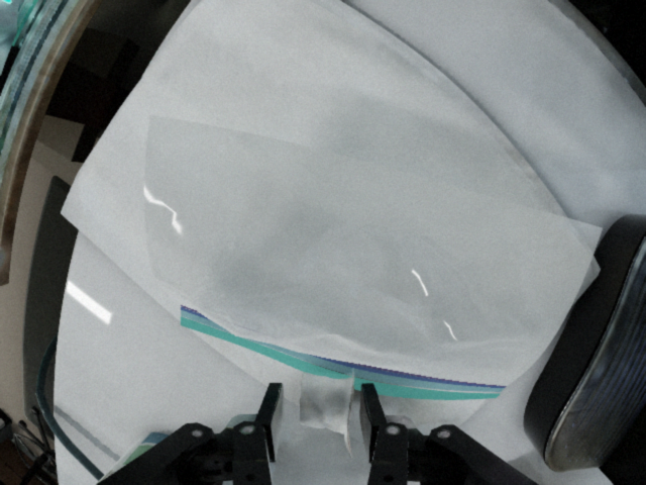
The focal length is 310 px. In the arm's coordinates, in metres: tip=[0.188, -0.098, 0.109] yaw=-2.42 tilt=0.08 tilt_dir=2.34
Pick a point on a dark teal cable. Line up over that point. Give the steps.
Dark teal cable: pixel (83, 458)
Where the gripper would land: (320, 382)
Error right in the image ~ -0.195 m
Error up in the image ~ -0.099 m
Image right, in the arm's axes = (cos(yaw), sin(yaw)) = (cos(-2.42), sin(-2.42)) = (-0.751, -0.661)
Image up, in the arm's axes = (-sin(yaw), cos(yaw)) = (0.661, -0.751)
Move = error right * image right + error up * image up = -0.195 * (-0.751, -0.661) + (-0.099) * (0.661, -0.751) = (0.081, 0.203) m
Target = tip + move = (0.188, -0.098) + (0.081, 0.203) = (0.269, 0.105) m
Distance to move = sqrt(0.081**2 + 0.203**2) = 0.219 m
Lined up to begin with (within 0.02 m)? 0.219 >= 0.02, so no
